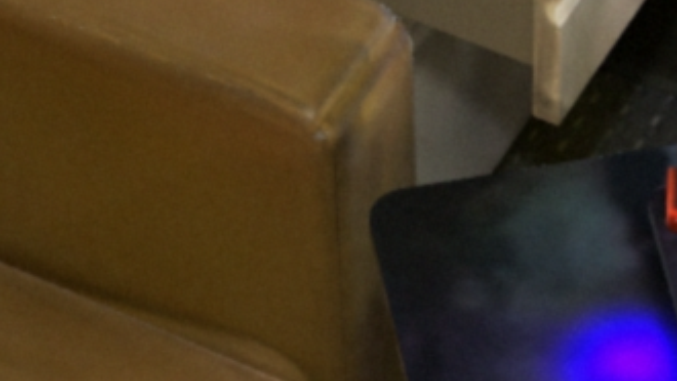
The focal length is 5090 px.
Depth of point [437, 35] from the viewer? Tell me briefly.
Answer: 3.54 m.
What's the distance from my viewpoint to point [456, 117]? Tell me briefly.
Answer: Maybe 3.64 m.
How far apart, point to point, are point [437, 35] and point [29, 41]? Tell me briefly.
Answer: They're about 0.53 m apart.
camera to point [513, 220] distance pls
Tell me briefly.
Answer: Close to 2.89 m.
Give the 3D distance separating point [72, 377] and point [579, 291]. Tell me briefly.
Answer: Around 0.44 m, point to point.
